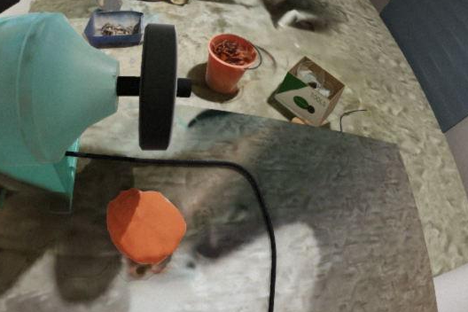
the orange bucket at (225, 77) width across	1.2 feet.
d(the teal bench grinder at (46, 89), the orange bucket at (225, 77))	5.0 feet.
